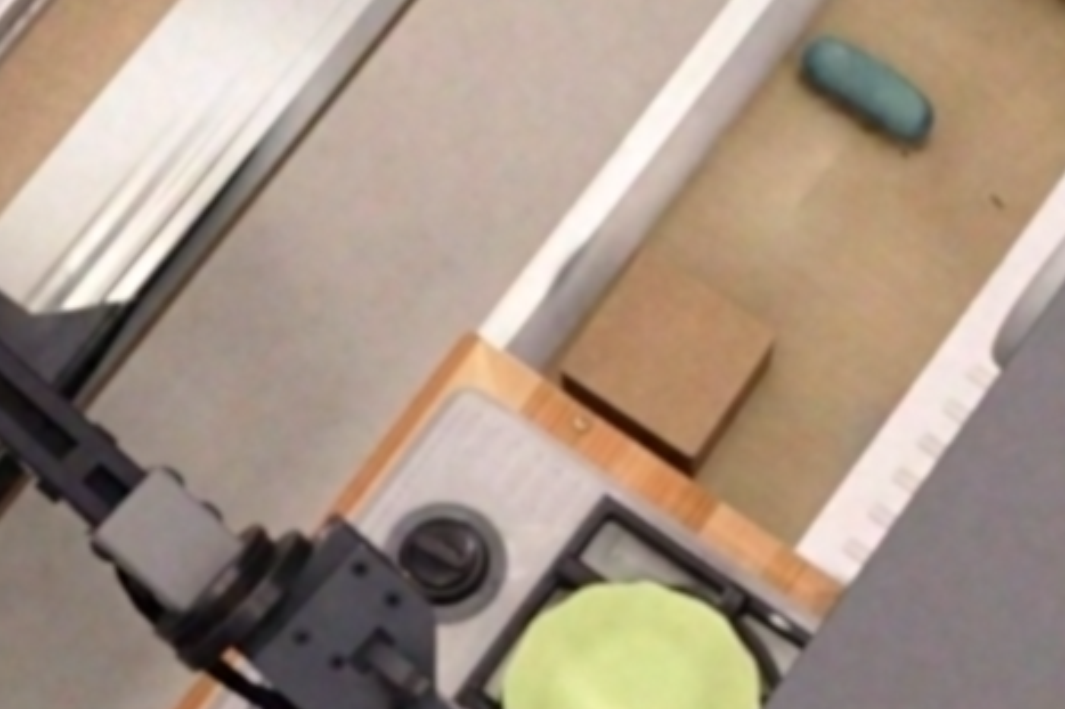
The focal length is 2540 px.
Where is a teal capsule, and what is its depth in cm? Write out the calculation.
Pixel: (897, 115)
Edges: (806, 43), (932, 129)
Apparent size = √((932 − 806)² + (129 − 43)²) = 153 px
Real size ≈ 6.9 cm
Depth = focal length × real size / apparent size = 2540 × 6.9 / 153 = 114.5 cm
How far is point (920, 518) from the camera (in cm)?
48.1
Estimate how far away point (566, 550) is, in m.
0.991
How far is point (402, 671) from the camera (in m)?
0.689
